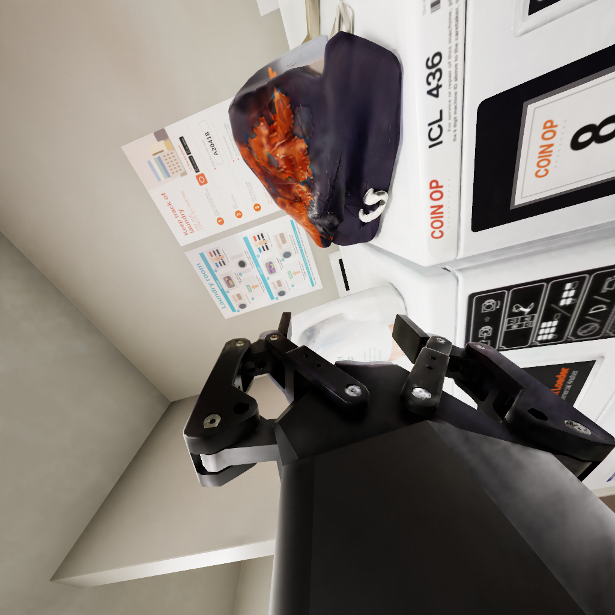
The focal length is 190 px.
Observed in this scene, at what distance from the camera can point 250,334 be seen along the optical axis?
1.21 m

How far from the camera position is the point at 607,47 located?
0.14 m

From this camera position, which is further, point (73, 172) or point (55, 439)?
point (55, 439)

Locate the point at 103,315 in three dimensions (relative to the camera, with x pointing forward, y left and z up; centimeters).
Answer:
(110.4, 116.8, -4.6)

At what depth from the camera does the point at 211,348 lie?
1.24 metres

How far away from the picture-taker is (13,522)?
2.328 ft

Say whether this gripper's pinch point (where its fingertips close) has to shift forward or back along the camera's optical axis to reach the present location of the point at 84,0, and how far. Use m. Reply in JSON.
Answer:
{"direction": "forward", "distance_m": 0.436}

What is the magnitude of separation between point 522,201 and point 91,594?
6.154 ft

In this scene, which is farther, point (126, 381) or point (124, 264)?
point (126, 381)

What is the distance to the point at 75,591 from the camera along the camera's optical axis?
0.79 m

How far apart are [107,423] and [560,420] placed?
1650 millimetres

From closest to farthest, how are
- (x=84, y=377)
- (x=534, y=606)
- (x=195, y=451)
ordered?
1. (x=534, y=606)
2. (x=195, y=451)
3. (x=84, y=377)

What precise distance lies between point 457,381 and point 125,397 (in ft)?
5.50

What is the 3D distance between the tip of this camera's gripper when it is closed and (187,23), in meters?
1.14

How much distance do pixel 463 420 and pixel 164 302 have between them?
133.2cm

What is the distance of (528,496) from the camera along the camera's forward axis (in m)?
0.03

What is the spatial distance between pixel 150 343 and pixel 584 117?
1.64m

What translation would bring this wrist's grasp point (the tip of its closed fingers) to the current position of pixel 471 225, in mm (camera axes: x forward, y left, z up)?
(31, -143, 96)

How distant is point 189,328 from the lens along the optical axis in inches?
45.93

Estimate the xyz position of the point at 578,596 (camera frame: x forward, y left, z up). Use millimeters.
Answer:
(21, -29, -31)

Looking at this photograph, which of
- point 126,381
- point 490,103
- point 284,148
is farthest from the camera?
point 126,381

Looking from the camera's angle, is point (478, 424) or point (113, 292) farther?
point (113, 292)

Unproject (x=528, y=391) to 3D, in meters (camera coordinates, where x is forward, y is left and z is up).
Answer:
(0.079, -0.091, -0.034)

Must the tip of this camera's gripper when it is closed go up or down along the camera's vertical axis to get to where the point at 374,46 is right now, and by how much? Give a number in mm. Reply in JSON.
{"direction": "up", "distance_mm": 245}

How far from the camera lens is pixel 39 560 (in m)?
0.74

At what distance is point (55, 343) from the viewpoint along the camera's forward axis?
95.2cm

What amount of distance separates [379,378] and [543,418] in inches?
2.22
